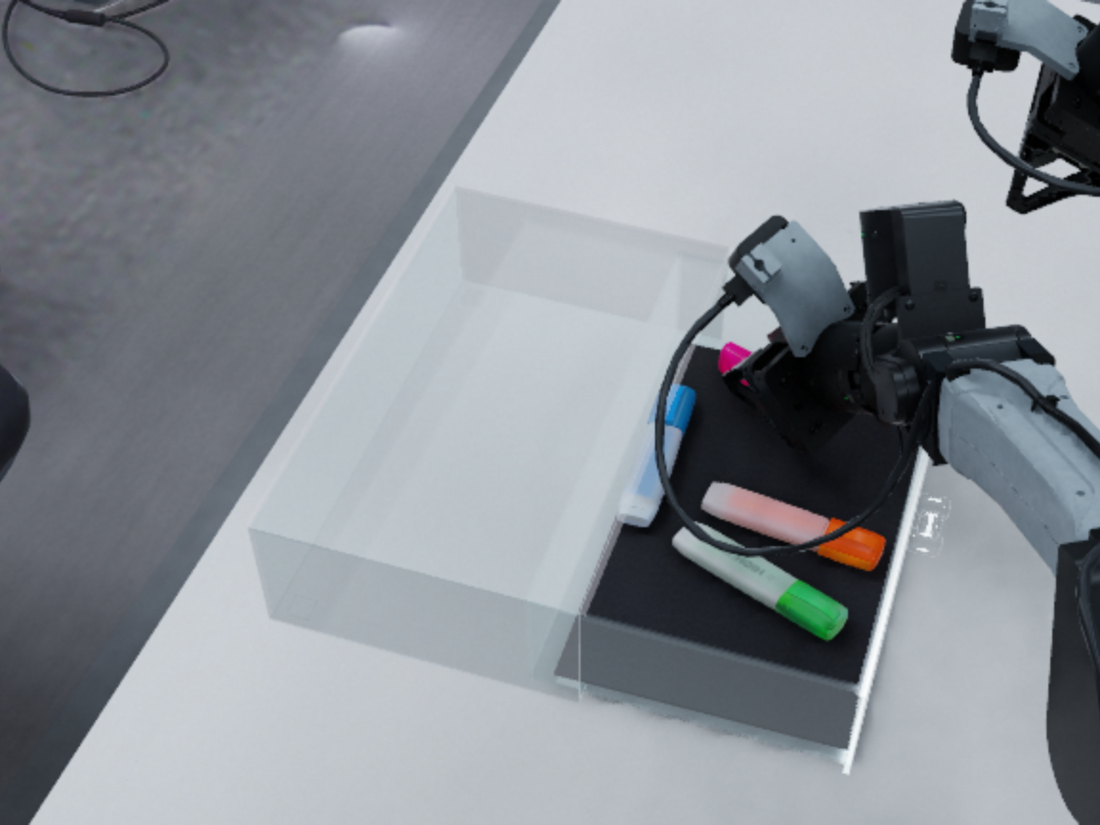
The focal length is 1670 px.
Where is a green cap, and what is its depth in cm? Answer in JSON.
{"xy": [829, 621], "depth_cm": 99.8}
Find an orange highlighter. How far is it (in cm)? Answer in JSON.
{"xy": [743, 501], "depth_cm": 106.1}
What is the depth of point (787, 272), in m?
1.028
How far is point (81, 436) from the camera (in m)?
2.103
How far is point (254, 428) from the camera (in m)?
2.125
